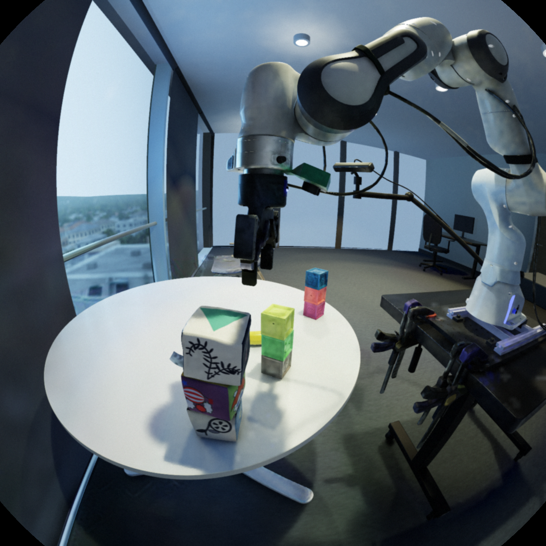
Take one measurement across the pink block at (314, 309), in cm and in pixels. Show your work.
Physical size: about 7.4 cm
Endpoints: (303, 308), (324, 310)
Size in pixels = sqrt((324 - 303)^2 + (310 - 308)^2) = 21 px
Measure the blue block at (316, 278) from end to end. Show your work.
Physical size: about 7.6 cm
Endpoints: (305, 277), (327, 279)
Size in pixels = sqrt((327 - 305)^2 + (279 - 277)^2) = 22 px
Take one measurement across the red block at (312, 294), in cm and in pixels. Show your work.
Physical size: about 7.4 cm
Endpoints: (304, 294), (325, 296)
Size in pixels = sqrt((325 - 304)^2 + (296 - 294)^2) = 21 px
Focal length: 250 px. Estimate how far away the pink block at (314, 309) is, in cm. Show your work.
Depth = focal length * physical size / size in pixels = 250 * 7.4 / 21 = 88.1 cm
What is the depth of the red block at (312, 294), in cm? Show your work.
Depth = focal length * physical size / size in pixels = 250 * 7.4 / 21 = 88.1 cm
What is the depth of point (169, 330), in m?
0.70
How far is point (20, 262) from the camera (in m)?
0.53
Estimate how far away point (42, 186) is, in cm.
59.7
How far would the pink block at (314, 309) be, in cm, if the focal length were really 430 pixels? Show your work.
Depth = focal length * physical size / size in pixels = 430 * 7.4 / 21 = 151.5 cm
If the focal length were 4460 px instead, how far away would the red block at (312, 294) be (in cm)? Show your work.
Depth = focal length * physical size / size in pixels = 4460 * 7.4 / 21 = 1571.6 cm
